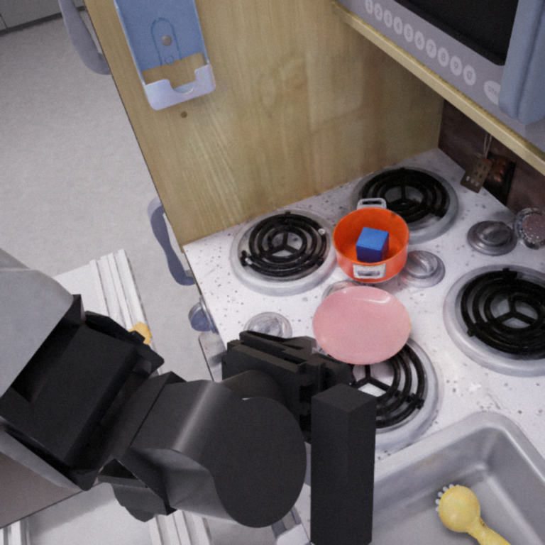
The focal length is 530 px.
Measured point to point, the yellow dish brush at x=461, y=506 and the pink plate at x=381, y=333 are 17.0 centimetres apart.
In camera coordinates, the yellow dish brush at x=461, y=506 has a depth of 47.1 centimetres.
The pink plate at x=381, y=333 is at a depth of 52.9 centimetres.
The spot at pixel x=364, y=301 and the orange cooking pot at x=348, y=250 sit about 9.2 centimetres from each other.
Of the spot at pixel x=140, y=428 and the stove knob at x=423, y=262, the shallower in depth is the spot at pixel x=140, y=428.
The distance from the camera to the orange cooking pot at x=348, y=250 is 63.0 centimetres.
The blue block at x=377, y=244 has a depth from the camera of 59.0 centimetres.
